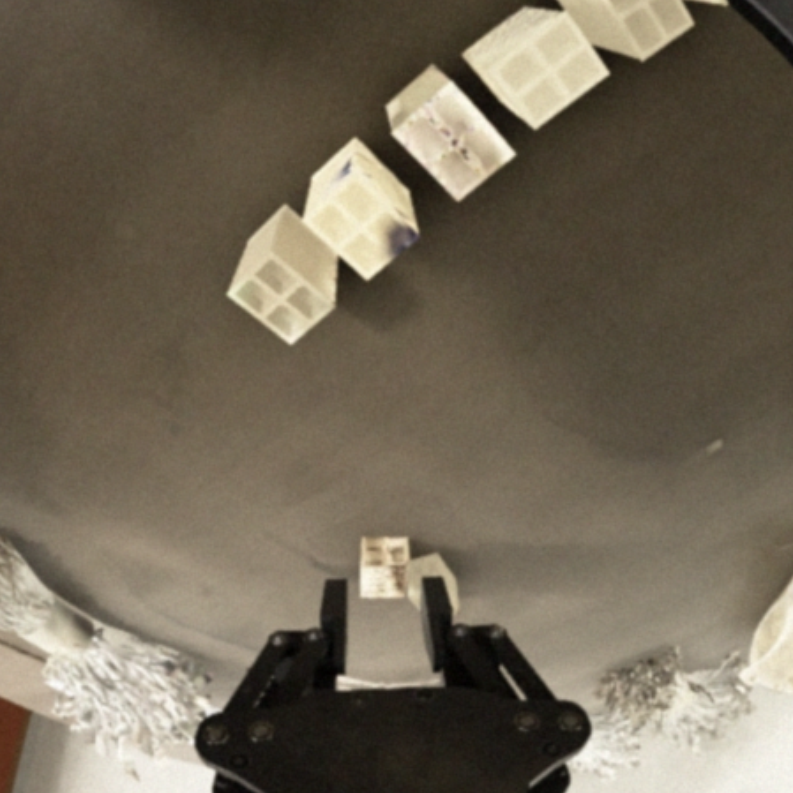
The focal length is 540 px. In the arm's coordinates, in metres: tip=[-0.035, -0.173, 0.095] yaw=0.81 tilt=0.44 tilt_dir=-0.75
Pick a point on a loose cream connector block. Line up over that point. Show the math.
Loose cream connector block: at (391, 557)
Going straight down, the gripper lands at: (382, 524)
Gap right in the picture ≈ 0.003 m
Gap up in the picture ≈ -0.011 m
Picture right, in the arm's axes = (cos(yaw), sin(yaw)) = (cos(0.81), sin(0.81)) = (0.689, 0.724)
Picture up, in the arm's axes = (-sin(yaw), cos(yaw)) = (-0.724, 0.689)
Move = gap right * picture right + gap up * picture up = 0.003 * (0.689, 0.724) + (-0.011) * (-0.724, 0.689) = (0.010, -0.005) m
New position = tip + move = (-0.035, -0.173) + (0.010, -0.005) = (-0.025, -0.178) m
Length of the move = sqrt(0.010^2 + (-0.005)^2) = 0.011 m
Lined up before the move (within 0.02 m)? 0.011 < 0.02, so yes
